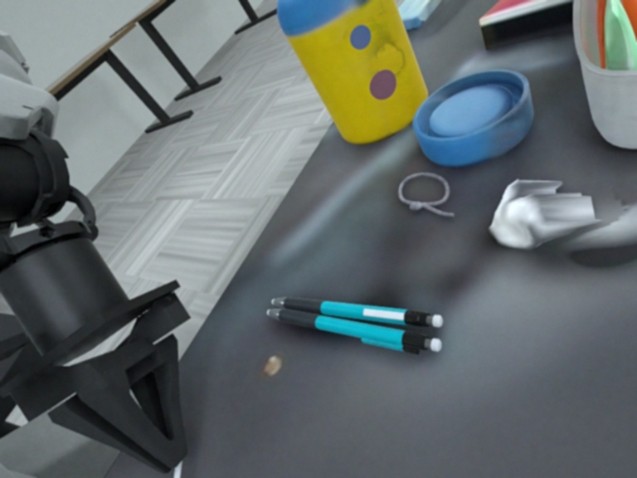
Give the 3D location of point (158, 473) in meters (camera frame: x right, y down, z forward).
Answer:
(-0.112, 0.165, 0.273)

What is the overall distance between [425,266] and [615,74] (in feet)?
0.50

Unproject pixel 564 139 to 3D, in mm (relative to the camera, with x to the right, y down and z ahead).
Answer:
(181, -74, 285)

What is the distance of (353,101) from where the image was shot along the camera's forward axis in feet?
1.22

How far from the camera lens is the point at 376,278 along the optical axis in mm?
289

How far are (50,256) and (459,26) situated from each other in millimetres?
503

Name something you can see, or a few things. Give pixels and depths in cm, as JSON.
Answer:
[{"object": "teal writing instrument", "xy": [391, 315], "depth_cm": 24.5}, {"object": "blue round lid", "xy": [457, 122], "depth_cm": 31.8}, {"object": "grey cord", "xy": [415, 205], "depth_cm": 31.0}, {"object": "crumpled white tissue", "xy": [538, 221], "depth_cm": 22.6}]

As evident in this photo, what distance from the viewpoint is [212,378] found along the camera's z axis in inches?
12.03

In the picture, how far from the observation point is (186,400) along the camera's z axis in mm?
305

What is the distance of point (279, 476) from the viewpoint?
22.8cm

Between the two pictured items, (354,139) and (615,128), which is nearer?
(615,128)

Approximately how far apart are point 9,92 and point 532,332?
0.38 m

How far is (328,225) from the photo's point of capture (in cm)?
35.7

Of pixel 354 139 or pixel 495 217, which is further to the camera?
pixel 354 139

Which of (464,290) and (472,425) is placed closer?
(472,425)

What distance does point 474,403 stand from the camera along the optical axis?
0.20 metres

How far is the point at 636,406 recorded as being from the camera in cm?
16.9

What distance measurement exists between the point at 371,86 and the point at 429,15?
0.28 m
